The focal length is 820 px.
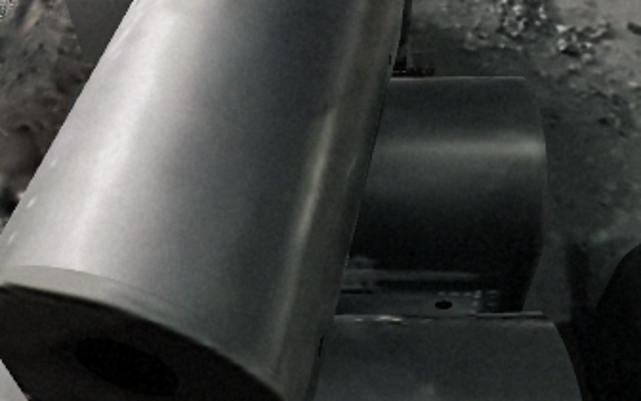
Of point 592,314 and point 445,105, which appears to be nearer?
point 445,105

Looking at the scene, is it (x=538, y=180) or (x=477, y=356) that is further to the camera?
(x=538, y=180)

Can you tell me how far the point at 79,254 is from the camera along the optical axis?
0.931ft

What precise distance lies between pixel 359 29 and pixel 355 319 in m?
0.161

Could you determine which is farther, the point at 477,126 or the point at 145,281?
the point at 477,126

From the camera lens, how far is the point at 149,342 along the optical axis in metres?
0.313

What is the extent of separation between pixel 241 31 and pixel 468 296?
0.294 meters

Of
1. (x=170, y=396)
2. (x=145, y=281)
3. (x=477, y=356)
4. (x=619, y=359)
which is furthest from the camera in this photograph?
(x=619, y=359)

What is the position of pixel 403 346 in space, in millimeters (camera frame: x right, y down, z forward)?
(41, 74, 437)

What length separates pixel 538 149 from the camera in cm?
51.6

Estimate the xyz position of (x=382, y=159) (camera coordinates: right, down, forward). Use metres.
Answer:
(0.038, -0.026, 0.515)

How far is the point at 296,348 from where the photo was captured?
1.075ft

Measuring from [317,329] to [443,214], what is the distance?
169mm

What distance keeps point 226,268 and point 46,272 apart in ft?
0.211

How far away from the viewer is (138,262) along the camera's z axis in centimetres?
28.4

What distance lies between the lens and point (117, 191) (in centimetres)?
30.0

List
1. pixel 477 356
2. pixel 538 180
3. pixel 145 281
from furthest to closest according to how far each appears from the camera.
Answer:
pixel 538 180 → pixel 477 356 → pixel 145 281

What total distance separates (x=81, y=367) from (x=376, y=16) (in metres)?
0.229

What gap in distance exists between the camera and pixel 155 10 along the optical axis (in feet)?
1.219

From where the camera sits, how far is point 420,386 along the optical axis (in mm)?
420

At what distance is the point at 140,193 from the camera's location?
300 mm

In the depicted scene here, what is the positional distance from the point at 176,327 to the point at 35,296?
0.058m

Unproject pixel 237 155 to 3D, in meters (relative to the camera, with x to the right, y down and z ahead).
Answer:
(-0.033, -0.018, 0.321)
